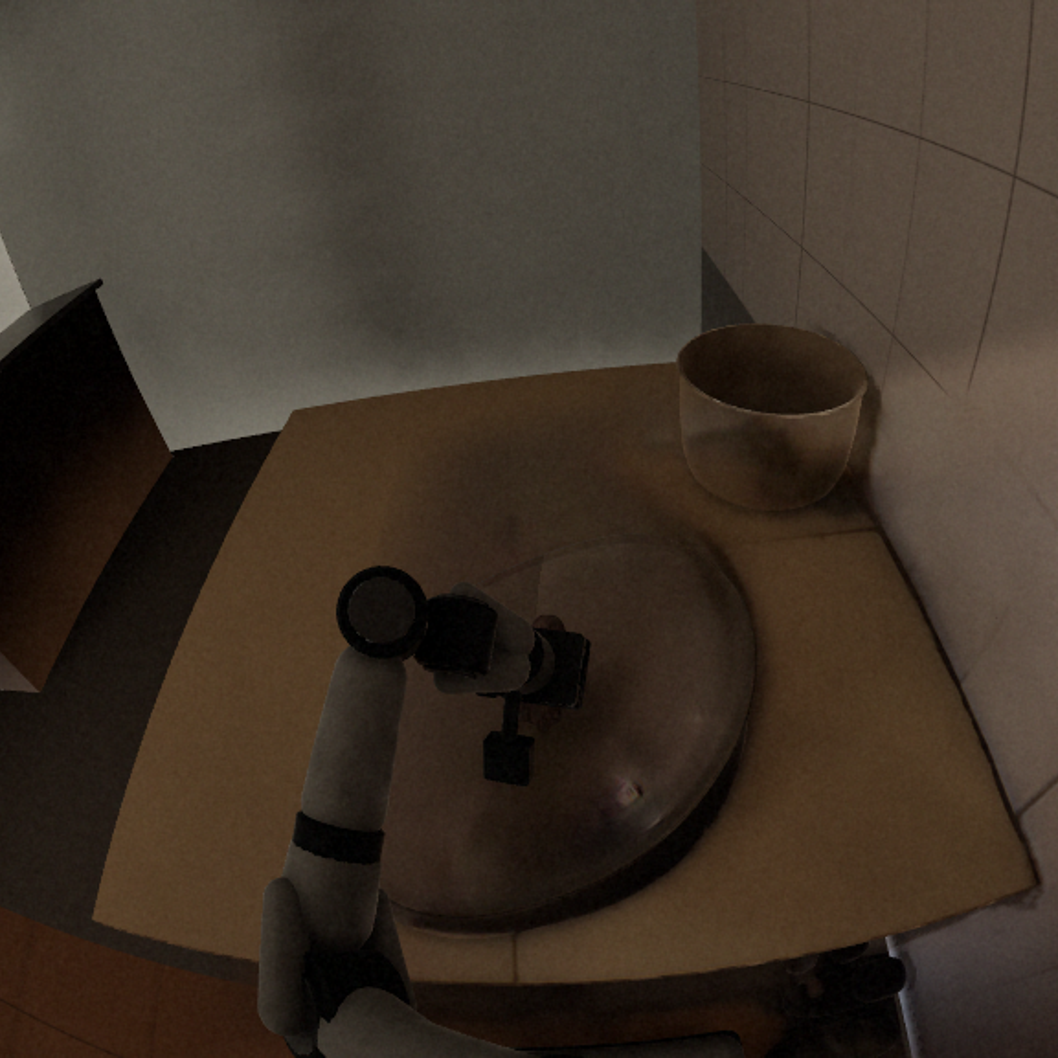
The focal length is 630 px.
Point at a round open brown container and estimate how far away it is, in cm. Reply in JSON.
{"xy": [779, 417], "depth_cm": 87.9}
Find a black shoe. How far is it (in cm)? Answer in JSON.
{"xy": [856, 979], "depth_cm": 84.6}
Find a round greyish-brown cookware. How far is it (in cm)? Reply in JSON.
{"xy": [641, 873], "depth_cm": 60.7}
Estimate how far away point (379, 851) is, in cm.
37.2
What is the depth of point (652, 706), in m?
0.682
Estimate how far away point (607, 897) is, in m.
0.594
